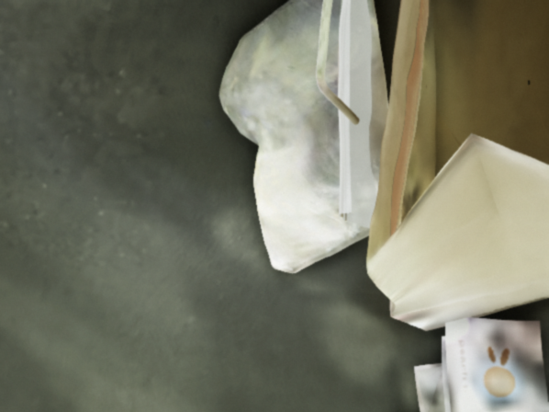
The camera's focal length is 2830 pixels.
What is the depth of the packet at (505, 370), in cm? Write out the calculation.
Real size ≈ 5.0 cm
Endpoints: (448, 375), (544, 368)
Apparent size = √((544 − 448)² + (375 − 368)²) = 96 px
Depth = focal length × real size ÷ apparent size = 2830 × 5.0 ÷ 96 = 147.4 cm
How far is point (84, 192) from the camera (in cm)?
153.7
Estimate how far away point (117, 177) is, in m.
1.536
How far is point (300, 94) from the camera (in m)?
1.495
